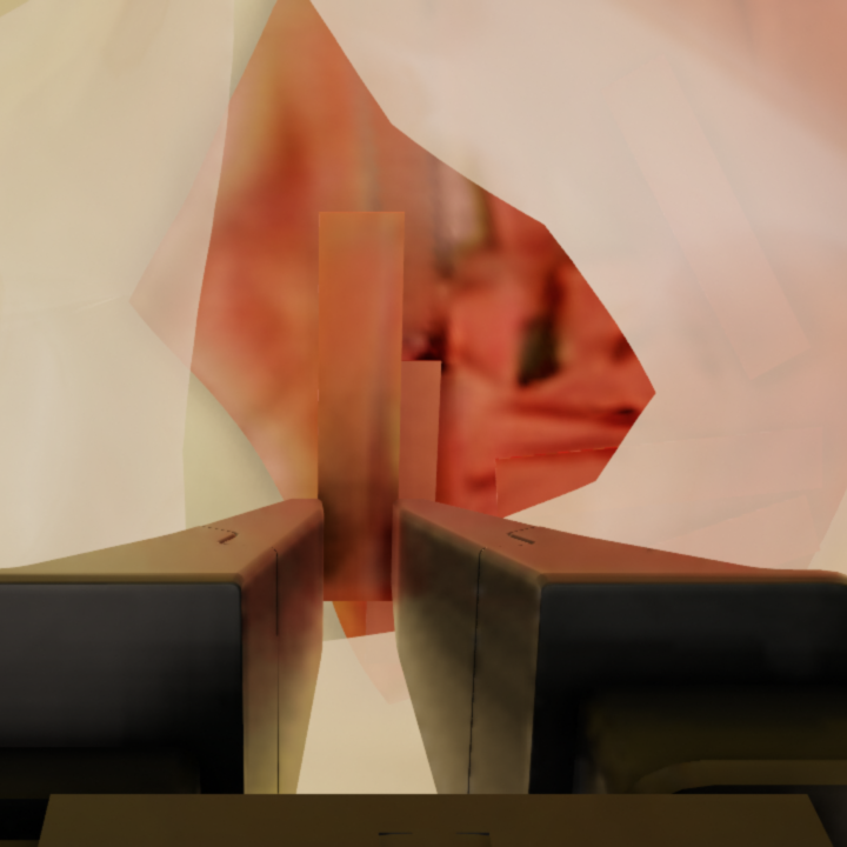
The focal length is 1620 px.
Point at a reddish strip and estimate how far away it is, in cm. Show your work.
Position in the image: (369, 351)
Edges: (359, 601), (361, 211)
Span in the image = √((361 - 359)² + (601 - 211)²) = 390 px
True span ≈ 4.9 cm
Depth = focal length · true span / span in the image = 1620 · 4.9 / 390 = 20.4 cm
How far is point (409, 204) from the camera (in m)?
0.233
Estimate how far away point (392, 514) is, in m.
0.198
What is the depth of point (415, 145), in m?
0.228
